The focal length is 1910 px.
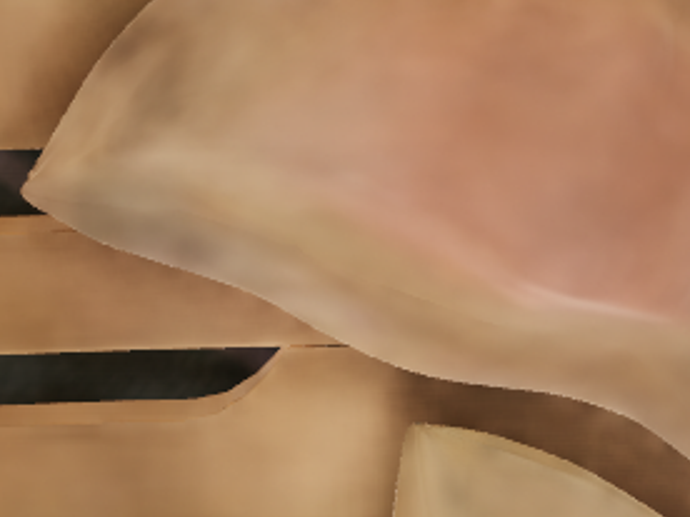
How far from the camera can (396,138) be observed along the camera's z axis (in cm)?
9.5

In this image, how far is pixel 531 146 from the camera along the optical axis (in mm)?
93

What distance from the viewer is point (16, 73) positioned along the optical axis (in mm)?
116

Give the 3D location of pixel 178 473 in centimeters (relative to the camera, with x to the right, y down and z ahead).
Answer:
(-1.1, 1.4, 12.3)

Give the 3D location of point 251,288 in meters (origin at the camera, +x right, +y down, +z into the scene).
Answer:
(-0.005, 0.002, 0.113)

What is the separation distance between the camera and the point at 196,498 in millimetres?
123

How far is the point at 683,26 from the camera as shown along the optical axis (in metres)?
0.103

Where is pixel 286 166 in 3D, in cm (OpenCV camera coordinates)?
(-0.3, -0.5, 9.9)

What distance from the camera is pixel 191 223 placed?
0.111 metres

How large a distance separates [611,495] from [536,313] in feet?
0.060

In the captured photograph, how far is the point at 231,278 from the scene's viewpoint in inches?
4.45

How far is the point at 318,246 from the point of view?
10.7 centimetres

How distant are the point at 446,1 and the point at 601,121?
0.038 feet

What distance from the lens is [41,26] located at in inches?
4.52
